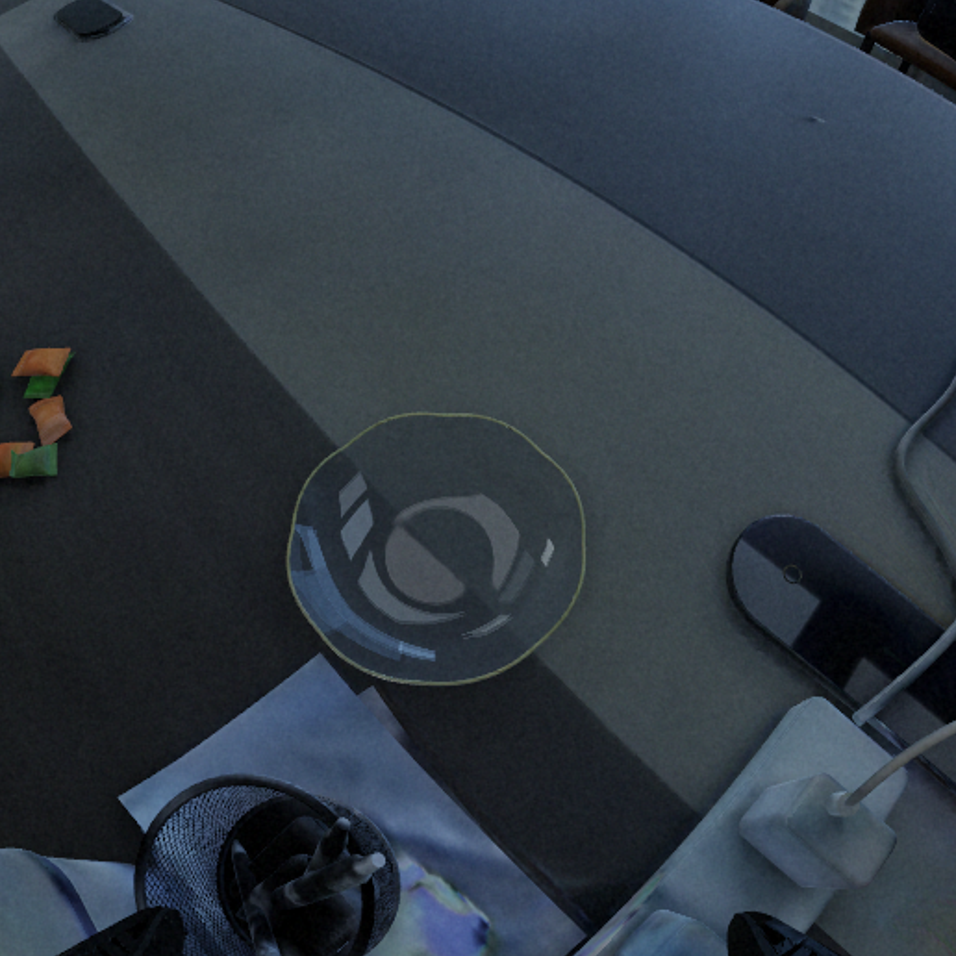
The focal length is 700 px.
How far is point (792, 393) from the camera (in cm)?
42.9
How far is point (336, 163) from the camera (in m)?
0.57
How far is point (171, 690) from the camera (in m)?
0.33
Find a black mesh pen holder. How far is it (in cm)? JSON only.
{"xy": [351, 929], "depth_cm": 21.7}
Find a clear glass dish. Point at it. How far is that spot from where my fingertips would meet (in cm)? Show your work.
Where the fingertips would meet: pixel (455, 856), depth ≈ 11.0 cm
Clear glass dish: pixel (469, 554), depth ≈ 37.0 cm
Forward = object depth - fingertip depth = 37.0 - 11.0 = 26.0 cm
Right of the fingertips ≈ 0.2 cm
Down from the fingertips ≈ -1.4 cm
Total distance = √(forward² + right² + down²) = √(26.0² + 0.2² + (-1.4)²) = 26.0 cm
